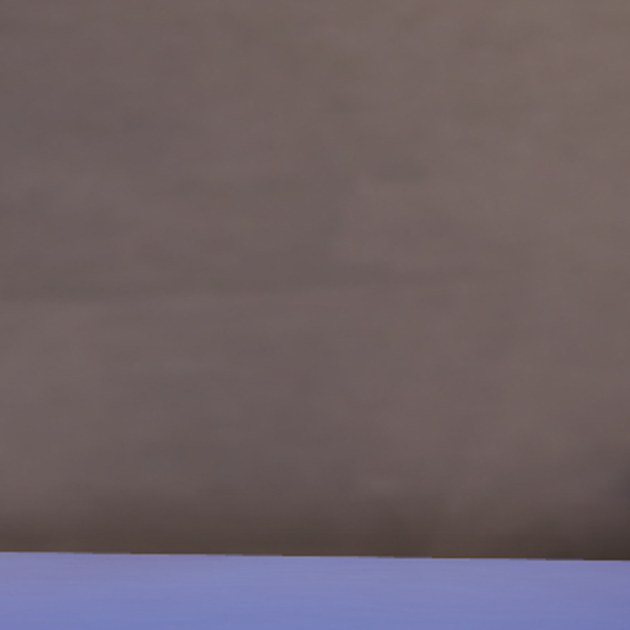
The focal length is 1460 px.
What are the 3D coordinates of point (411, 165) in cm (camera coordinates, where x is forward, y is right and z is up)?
(14.5, 1.0, 1.5)

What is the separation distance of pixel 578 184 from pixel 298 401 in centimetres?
3.5

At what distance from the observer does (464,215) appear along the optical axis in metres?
0.145

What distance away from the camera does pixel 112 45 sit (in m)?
0.144

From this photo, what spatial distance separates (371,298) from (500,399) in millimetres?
16

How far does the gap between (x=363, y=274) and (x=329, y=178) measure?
0.010 meters

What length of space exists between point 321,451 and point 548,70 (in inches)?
1.74

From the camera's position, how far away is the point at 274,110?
0.145m

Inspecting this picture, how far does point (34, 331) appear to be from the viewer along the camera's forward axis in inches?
5.59

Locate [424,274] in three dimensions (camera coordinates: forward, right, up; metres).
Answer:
(0.145, 0.011, 0.004)

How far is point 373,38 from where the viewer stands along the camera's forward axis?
0.479ft

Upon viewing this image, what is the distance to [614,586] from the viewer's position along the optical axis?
0.111 metres

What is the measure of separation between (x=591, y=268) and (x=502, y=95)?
0.019m

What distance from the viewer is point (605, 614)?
93mm

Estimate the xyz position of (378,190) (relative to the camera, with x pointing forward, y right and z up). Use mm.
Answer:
(145, 6, 12)

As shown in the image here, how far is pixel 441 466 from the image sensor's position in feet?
0.471

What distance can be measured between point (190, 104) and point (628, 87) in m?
0.044

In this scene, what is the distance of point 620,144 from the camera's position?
147 mm
